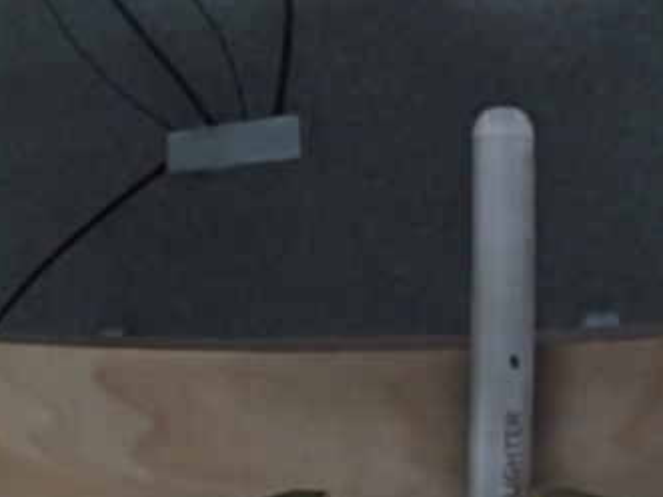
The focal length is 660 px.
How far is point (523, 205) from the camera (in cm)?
12.4
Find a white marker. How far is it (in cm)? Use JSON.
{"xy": [493, 329], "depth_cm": 12.3}
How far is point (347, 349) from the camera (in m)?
0.143
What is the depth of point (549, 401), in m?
0.131
